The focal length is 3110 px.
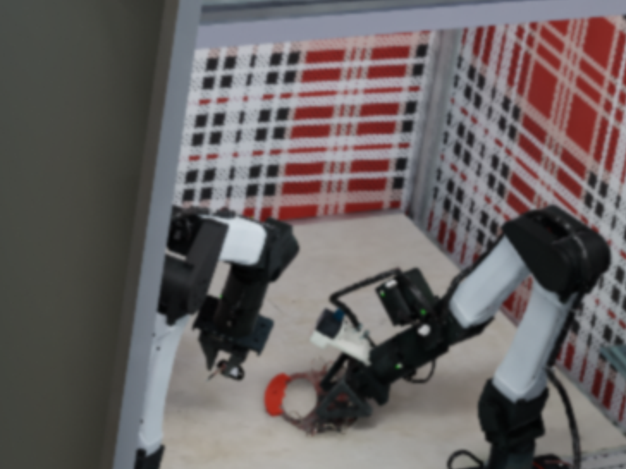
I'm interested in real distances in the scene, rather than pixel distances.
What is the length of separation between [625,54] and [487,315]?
1.614ft

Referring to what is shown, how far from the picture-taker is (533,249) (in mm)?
4117

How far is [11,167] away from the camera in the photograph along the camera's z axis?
10.604ft

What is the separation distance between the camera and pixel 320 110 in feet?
16.109

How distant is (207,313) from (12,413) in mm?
974

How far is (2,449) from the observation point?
3.333 meters

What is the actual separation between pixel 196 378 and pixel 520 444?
0.495 metres

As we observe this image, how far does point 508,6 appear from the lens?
11.661 ft

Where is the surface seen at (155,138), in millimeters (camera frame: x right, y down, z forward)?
(-147, -90, 2898)

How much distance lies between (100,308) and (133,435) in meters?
0.129

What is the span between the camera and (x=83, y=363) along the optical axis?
3.117 meters

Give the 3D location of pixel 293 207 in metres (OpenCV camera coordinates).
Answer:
(-0.032, -0.044, 4.981)

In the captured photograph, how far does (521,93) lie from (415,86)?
0.245 metres

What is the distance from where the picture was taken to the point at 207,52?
4.751 metres

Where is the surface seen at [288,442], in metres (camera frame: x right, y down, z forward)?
(-0.035, 0.291, 4.348)

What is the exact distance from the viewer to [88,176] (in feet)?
10.034

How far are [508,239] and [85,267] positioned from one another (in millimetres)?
1165

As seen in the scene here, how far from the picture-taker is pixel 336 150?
195.30 inches
